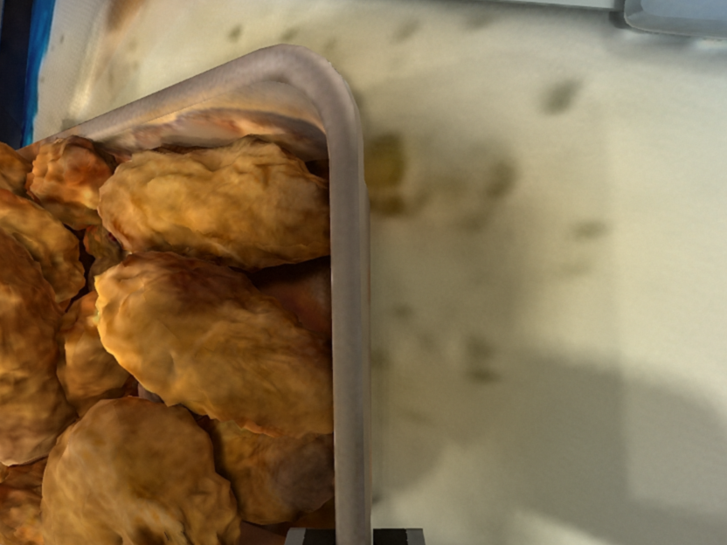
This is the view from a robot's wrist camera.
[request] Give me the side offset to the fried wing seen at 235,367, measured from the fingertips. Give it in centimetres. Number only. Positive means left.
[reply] 3.7
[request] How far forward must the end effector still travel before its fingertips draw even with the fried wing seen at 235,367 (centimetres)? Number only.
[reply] 0.7
